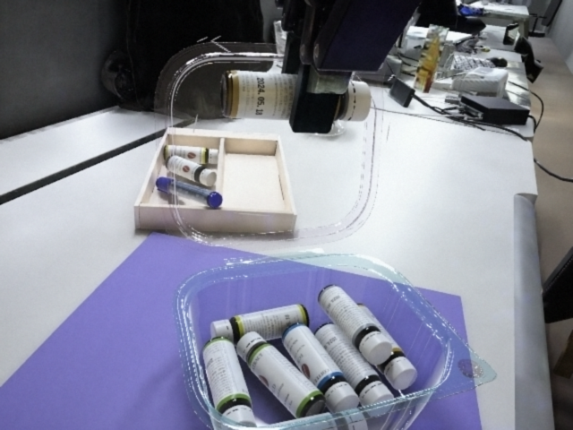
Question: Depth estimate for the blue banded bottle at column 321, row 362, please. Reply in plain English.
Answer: Estimated at 0.34 metres.

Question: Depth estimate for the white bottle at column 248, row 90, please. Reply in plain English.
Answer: Estimated at 0.24 metres.

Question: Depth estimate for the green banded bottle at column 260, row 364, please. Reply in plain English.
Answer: Estimated at 0.34 metres.

